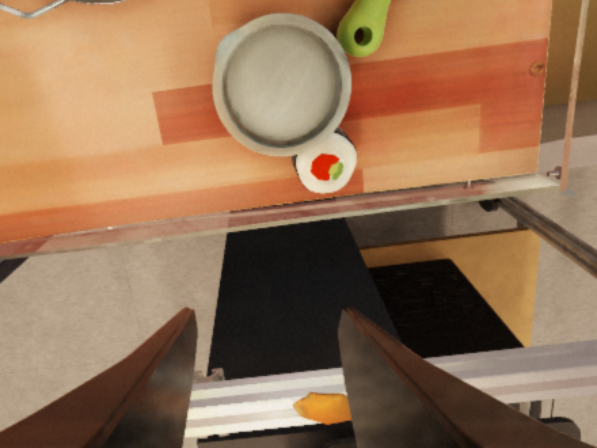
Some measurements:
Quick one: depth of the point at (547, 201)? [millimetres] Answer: 890 mm
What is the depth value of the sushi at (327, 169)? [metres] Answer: 0.252 m
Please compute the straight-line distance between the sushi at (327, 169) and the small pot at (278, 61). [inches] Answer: 2.4 in
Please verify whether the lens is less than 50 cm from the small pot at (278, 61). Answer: Yes
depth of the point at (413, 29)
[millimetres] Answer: 258 mm
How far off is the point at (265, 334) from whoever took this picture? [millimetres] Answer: 370 mm
